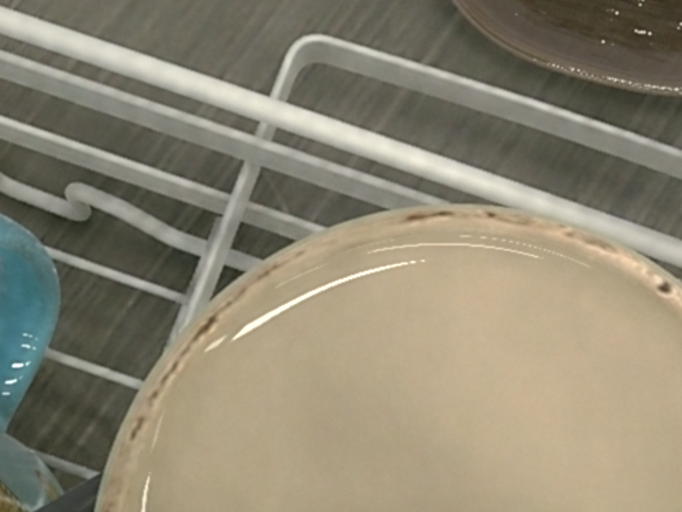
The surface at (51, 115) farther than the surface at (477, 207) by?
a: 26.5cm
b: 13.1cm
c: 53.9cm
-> a
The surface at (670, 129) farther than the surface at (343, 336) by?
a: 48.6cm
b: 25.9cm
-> b
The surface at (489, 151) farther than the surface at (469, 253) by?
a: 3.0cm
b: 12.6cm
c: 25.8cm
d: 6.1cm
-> c
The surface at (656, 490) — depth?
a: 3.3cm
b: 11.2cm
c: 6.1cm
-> b
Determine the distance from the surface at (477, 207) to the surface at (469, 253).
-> 0.5cm
